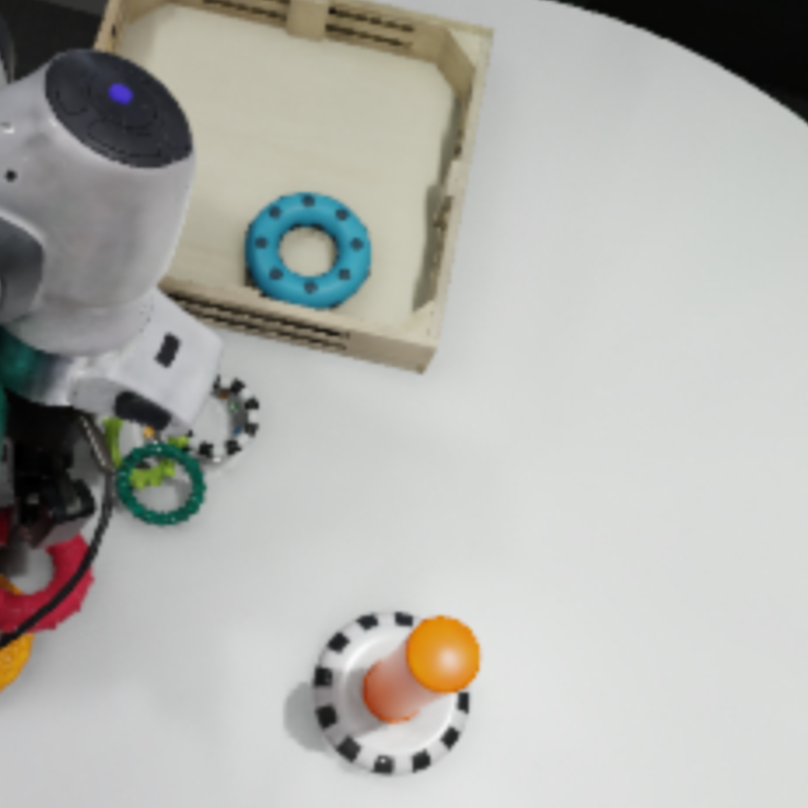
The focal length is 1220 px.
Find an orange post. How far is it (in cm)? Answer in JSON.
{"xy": [404, 662], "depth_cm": 65.2}
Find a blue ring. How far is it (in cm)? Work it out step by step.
Location: (274, 281)
Edge pixels: (244, 251), (369, 251)
Span in pixels = 369 - 244 = 125 px
True span ≈ 9.4 cm
Depth = focal length × true span / span in pixels = 1220 × 9.4 / 125 = 91.7 cm
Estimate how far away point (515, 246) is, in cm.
95.8
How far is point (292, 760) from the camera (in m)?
0.802
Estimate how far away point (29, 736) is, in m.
0.793
